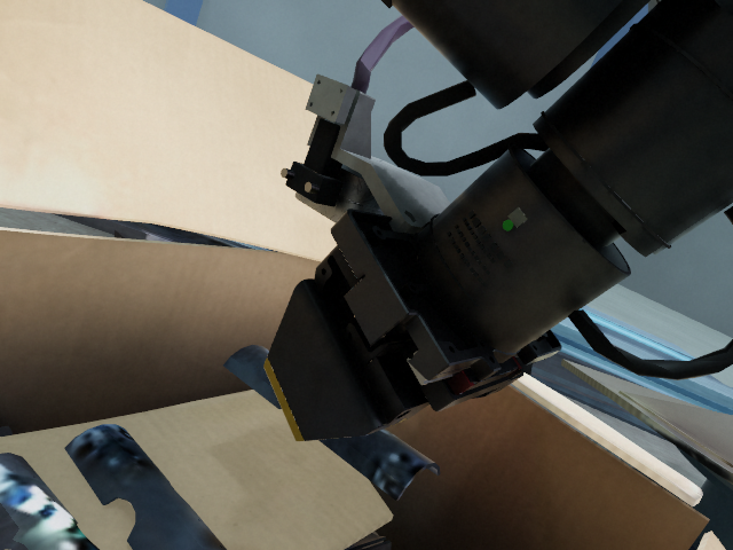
[request] I need the actual distance from point 320,519 to the housing near 383,448, not the on-screen one. Give it in millimeters.
[reply] 86 mm
[request] whats closer to the camera the housing near 383,448 or point 489,83
[reply] Point 489,83, I think.
[request] Measure how far point 47,466 and point 489,83 are from each other. Give it in millimeters.
[reply] My estimate is 253 mm.
[request] Length of the straight line joining point 290,312 and point 557,427, in millimeters?
[reply] The distance is about 162 mm.
